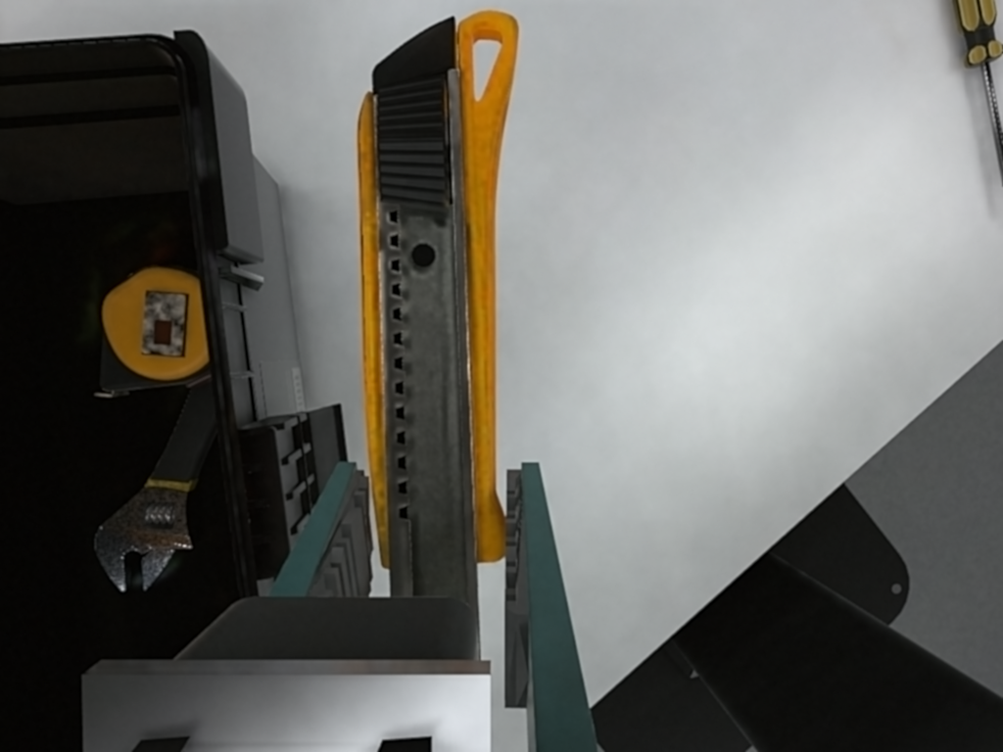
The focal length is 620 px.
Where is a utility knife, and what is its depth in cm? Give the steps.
Position in the image: (407, 130)
Opposite edges: (361, 331), (495, 335)
Size in pixels = sqrt((495 - 361)**2 + (335 - 331)**2) = 134 px
Physical size ~ 2.9 cm
Distance = focal length * physical size / size in pixels = 620 * 2.9 / 134 = 13.4 cm
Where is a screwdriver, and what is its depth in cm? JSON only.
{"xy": [982, 52], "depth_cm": 39.2}
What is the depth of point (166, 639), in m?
0.376
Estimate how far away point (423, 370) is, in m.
0.136
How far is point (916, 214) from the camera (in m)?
0.409
